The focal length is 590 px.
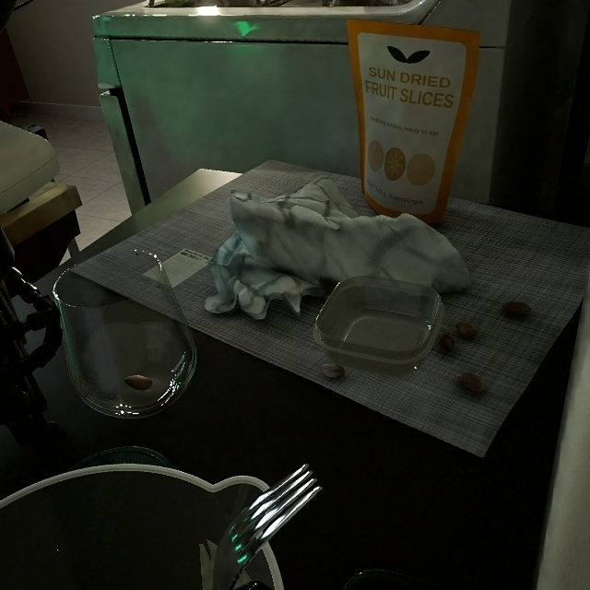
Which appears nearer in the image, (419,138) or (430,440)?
(430,440)

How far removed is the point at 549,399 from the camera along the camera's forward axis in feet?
1.336

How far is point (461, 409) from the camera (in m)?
0.405

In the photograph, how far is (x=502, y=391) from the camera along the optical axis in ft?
1.366

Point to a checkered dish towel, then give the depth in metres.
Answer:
[314,261], 0.509 metres

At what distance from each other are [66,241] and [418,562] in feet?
2.276

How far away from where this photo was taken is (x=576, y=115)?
143.9 cm

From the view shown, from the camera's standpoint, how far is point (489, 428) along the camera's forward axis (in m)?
0.389

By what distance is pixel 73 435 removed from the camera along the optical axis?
0.420 metres

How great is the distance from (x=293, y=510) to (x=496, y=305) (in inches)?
13.74

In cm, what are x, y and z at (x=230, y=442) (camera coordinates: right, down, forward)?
(-4.4, 10.1, 40.2)

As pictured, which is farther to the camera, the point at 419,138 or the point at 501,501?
the point at 419,138

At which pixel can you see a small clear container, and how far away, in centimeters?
[360,316], 49.9 centimeters

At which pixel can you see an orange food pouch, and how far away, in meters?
(397,91), 0.584 meters

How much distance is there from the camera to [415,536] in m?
0.333

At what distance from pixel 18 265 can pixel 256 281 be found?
43.0 cm

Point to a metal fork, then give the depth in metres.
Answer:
(231, 572), 0.200 metres

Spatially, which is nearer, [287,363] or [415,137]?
[287,363]

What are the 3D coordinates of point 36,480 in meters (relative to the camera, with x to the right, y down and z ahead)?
(-0.172, 0.124, 0.390)

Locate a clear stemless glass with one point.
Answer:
[112,298]

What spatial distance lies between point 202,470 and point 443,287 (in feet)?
0.857

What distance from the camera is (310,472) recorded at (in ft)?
0.692

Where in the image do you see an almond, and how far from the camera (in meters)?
[467, 383], 0.415 meters
